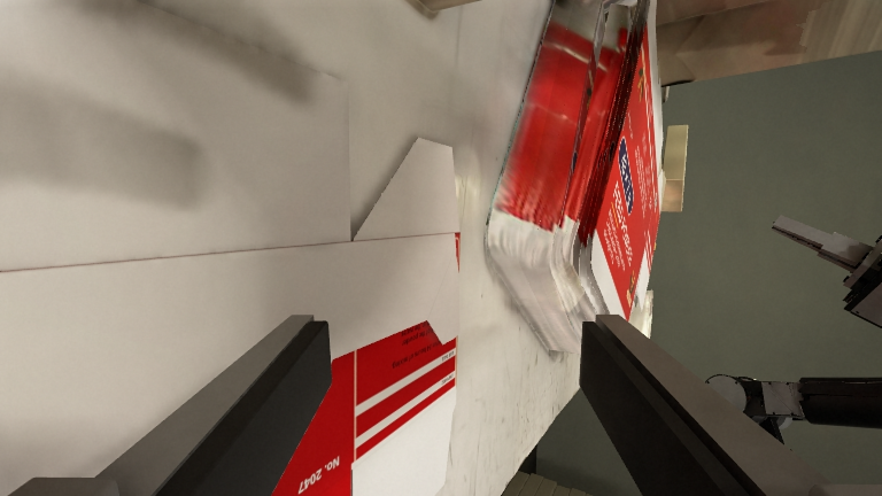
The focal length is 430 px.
Question: alignment move for the red flat box near [640, 186]? In inches, please.
Answer: 7.0 right, then 0.4 up

Question: How do I reposition the tool tip sideways and up or down so it's aimed at the surface at [289, 218]? In inches, please.
Answer: 2.1 left, then 0.6 up

Question: How far does the hand have to reach forward to get level with the red flat box near [640, 186]? In inches, please.
Answer: 13.6

Question: I need the approach-axis distance from the fingertips to the surface at [289, 218]. In inches, please.
Answer: 2.5

Question: What left-right and up-down translation of the end effector aligns it with the surface at [610, 90], leaving depth alone? In inches, please.
Answer: 4.8 right, then 3.5 up

Question: Does the surface at [254, 296] lie left or right of the jaws?
Answer: left

Question: how far do I still have to push forward to be even with the surface at [254, 296]
In inches, please.
Answer: 1.9

